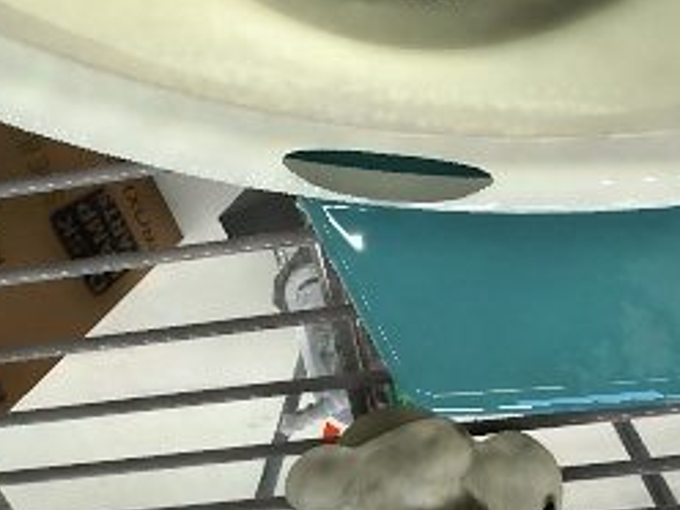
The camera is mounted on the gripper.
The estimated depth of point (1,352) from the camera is 11.9 cm.
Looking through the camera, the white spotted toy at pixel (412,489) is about 8.7 cm away.
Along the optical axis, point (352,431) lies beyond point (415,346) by 8.0 cm.
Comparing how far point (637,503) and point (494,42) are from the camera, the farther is point (637,503).
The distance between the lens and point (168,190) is 91.2 cm.
